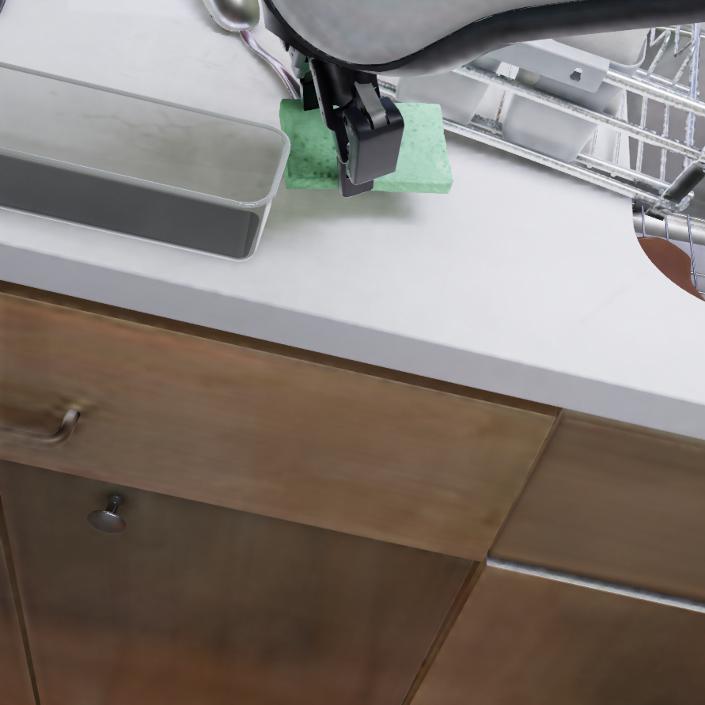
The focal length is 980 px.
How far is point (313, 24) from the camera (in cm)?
33.2
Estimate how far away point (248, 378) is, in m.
0.655
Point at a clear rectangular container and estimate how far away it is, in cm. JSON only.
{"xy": [217, 200], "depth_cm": 55.7}
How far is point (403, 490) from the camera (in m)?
0.725
